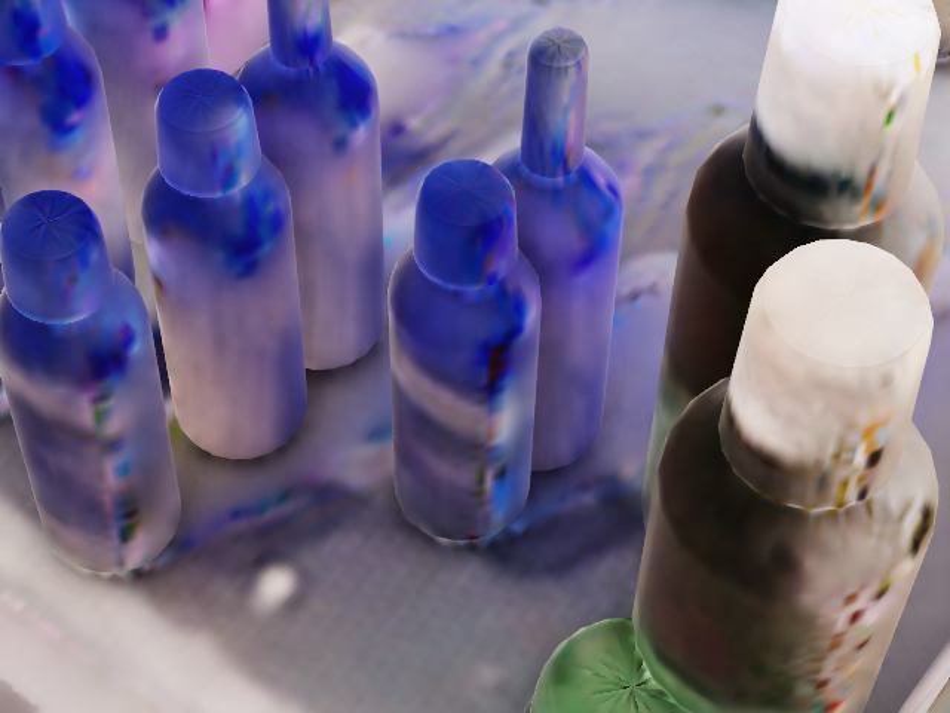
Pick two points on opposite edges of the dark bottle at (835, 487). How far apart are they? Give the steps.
Actual size ≈ 3.8 cm
Edge pixels: (660, 457), (937, 505)
Size in the image = √((937 - 660)² + (505 - 457)²) = 281 px
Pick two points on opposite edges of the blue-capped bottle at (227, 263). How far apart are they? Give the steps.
Actual size ≈ 2.4 cm
Edge pixels: (150, 270), (295, 257)
Size in the image = √((295 - 150)² + (270 - 257)²) = 146 px
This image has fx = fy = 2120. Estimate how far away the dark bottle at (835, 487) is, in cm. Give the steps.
Distance from the camera = focal length × actual size / size in the image = 2120 × 3.8 / 281 = 28.7 cm
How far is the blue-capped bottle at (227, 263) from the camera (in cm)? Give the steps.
Distance from the camera = focal length × actual size / size in the image = 2120 × 2.4 / 146 = 34.8 cm
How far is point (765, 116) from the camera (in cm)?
28.7
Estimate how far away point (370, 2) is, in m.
0.450
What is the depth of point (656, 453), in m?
0.352
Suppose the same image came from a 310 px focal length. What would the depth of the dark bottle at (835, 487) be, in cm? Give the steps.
Distance from the camera = focal length × actual size / size in the image = 310 × 3.8 / 281 = 4.2 cm
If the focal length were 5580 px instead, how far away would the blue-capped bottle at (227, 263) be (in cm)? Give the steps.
Distance from the camera = focal length × actual size / size in the image = 5580 × 2.4 / 146 = 91.7 cm
